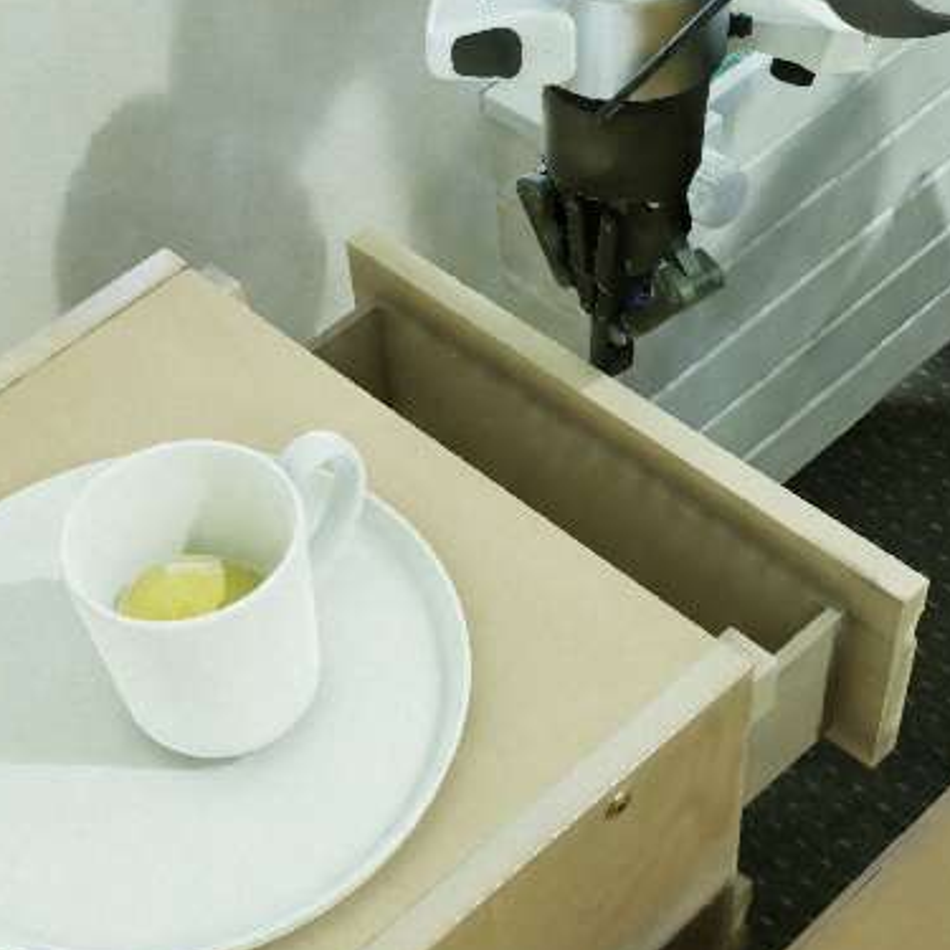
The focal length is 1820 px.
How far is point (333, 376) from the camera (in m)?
0.87
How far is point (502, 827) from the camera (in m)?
0.71
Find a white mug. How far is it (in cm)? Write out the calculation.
Location: (229, 659)
Edge pixels: (205, 441), (227, 754)
Span in pixels = sqrt((227 - 205)^2 + (754 - 441)^2) = 314 px
Physical span ≈ 12.2 cm
Depth = focal length * physical span / span in pixels = 1820 * 12.2 / 314 = 70.7 cm
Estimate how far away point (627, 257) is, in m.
0.86
